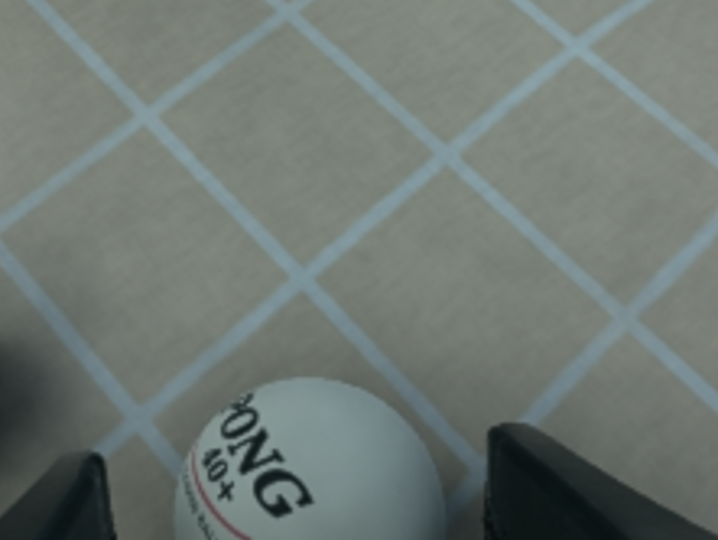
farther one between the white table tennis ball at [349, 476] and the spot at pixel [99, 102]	the spot at pixel [99, 102]
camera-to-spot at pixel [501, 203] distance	0.169 metres
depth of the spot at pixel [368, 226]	0.164 metres
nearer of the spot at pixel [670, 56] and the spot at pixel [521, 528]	the spot at pixel [521, 528]
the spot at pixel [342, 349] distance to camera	0.155 metres
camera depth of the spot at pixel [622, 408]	0.157 metres
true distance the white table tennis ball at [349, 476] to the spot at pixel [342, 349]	0.048 metres
